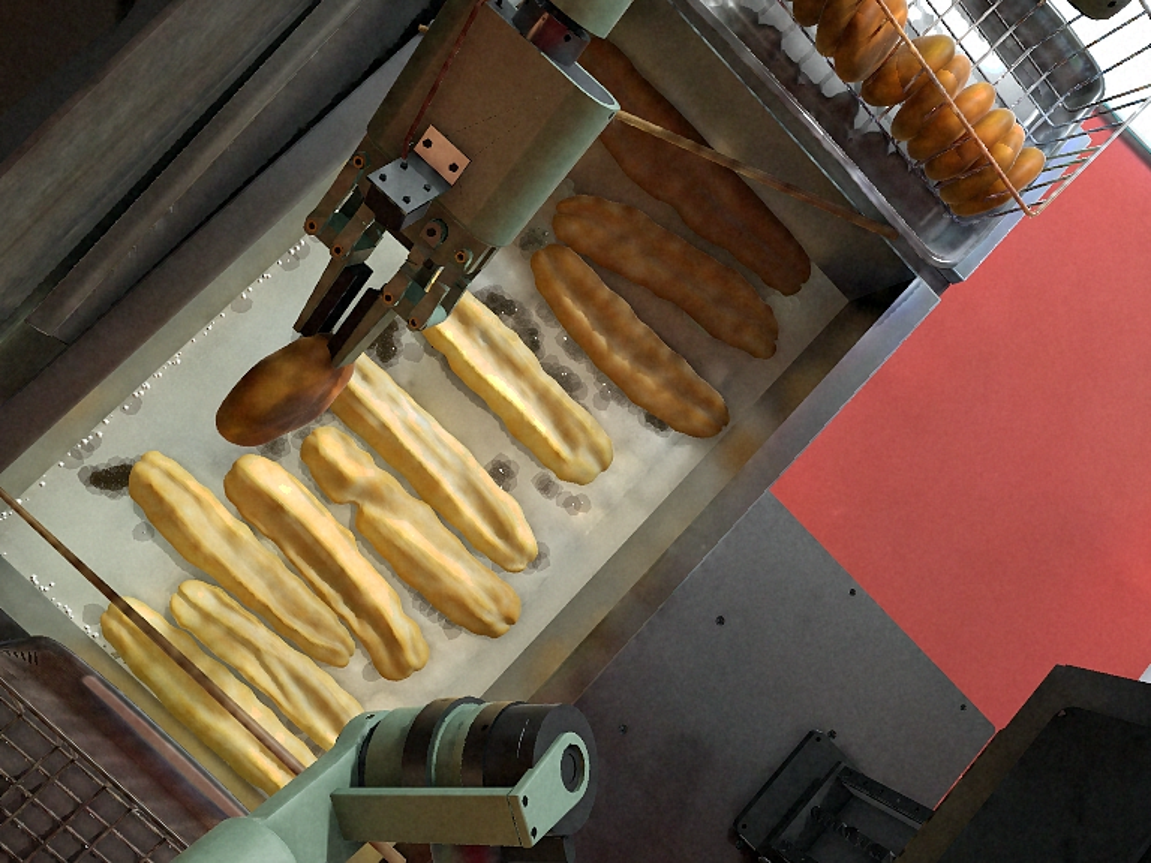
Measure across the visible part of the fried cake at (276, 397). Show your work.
Real size: about 7.9 cm
Opposite edges: (225, 438), (331, 355)
Size in the image = sqrt((331 - 225)^2 + (438 - 355)^2) = 135 px
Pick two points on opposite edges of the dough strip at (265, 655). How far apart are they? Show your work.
Real size: about 4.8 cm
Opposite edges: (245, 678), (280, 638)
Size in the image = sqrt((280 - 245)^2 + (678 - 638)^2) = 53 px
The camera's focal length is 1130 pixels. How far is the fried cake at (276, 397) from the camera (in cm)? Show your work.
Depth = focal length * real size / size in the image = 1130 * 7.9 / 135 = 66.1 cm
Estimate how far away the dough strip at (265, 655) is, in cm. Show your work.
Depth = focal length * real size / size in the image = 1130 * 4.8 / 53 = 102.3 cm
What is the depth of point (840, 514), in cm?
191.1
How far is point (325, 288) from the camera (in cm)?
62.0
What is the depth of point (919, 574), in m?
1.939
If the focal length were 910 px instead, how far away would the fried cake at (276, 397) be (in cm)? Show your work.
Depth = focal length * real size / size in the image = 910 * 7.9 / 135 = 53.3 cm
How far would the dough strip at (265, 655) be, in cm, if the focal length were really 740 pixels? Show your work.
Depth = focal length * real size / size in the image = 740 * 4.8 / 53 = 67.0 cm
